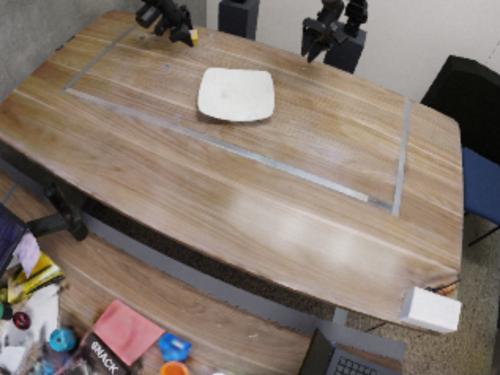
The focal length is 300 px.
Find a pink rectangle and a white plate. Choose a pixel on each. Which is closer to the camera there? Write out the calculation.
Pink rectangle: at (122, 331), depth ≈ 59.3 cm
White plate: at (231, 100), depth ≈ 83.7 cm
Compare the depths: 59.3 < 83.7
Answer: pink rectangle
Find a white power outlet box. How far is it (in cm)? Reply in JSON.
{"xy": [442, 317], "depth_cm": 50.7}
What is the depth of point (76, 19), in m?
0.97
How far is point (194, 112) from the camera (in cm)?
80.7
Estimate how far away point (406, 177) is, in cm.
75.4
